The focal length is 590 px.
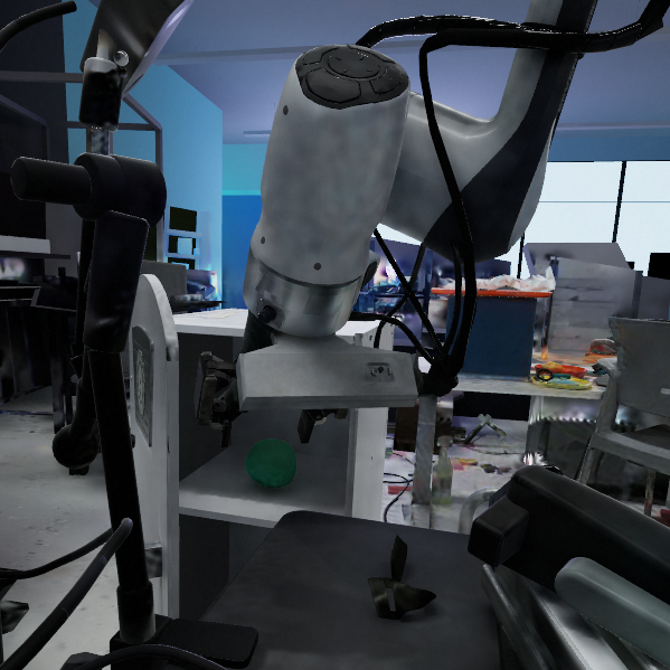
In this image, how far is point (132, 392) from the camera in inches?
24.36

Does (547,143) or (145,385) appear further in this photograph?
(145,385)

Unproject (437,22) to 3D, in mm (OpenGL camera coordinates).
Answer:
(66, 202, -414)

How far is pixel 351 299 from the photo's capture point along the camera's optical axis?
1.466 ft

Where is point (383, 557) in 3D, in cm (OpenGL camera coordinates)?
(3.2, -15.0, -38.5)

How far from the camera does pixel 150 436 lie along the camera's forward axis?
0.484 metres

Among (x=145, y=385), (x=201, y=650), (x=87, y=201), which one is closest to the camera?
(x=87, y=201)

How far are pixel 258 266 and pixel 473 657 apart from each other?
0.920ft

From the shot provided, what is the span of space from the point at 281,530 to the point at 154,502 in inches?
5.12

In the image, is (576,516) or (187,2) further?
(187,2)

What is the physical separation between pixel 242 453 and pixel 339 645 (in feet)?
2.046

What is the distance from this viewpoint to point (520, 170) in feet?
1.356

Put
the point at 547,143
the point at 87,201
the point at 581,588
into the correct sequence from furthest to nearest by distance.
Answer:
the point at 547,143, the point at 87,201, the point at 581,588

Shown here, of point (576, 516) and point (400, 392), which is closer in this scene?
point (576, 516)

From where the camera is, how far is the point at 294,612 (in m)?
0.313

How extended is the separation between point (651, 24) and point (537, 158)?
0.294 ft

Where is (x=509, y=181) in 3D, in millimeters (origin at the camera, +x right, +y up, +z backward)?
(114, 99, -412)

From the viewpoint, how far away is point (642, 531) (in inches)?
8.86

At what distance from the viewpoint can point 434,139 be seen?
398 millimetres

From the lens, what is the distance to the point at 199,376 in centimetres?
50.4

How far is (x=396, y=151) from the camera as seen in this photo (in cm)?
38.4

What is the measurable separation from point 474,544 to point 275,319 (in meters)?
0.241

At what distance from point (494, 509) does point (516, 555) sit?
2.7 centimetres
